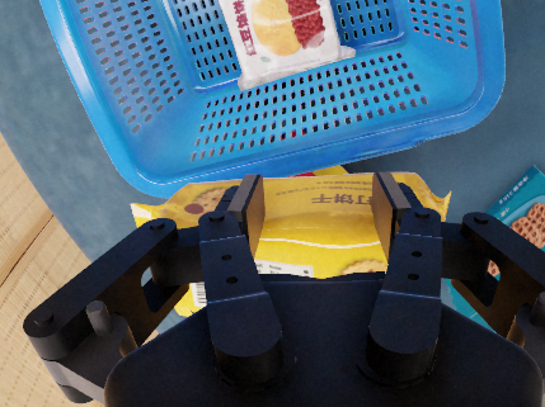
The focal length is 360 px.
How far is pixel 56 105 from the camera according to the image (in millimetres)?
334

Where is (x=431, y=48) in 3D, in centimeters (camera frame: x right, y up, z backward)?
(11.5, 11.1, -22.9)

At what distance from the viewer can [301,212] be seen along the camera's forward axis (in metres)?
0.156

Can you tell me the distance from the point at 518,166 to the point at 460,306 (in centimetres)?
16.4

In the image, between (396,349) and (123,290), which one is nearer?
(396,349)

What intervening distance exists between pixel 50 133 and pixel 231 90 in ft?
0.748

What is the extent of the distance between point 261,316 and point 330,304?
0.78 inches

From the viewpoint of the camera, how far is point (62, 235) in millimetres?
1070

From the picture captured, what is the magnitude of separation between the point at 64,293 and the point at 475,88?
8.92 inches

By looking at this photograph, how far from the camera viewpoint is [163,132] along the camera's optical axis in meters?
0.269

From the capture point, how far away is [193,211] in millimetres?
169

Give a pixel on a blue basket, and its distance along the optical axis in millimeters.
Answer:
(173, 132), 275 millimeters

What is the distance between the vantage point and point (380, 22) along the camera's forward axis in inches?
9.97

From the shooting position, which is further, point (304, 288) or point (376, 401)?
point (304, 288)

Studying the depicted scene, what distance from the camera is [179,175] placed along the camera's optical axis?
0.798 ft

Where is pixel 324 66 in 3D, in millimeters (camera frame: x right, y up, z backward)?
(41, 110, -276)

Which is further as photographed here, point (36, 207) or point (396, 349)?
point (36, 207)

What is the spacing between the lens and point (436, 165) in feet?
1.102
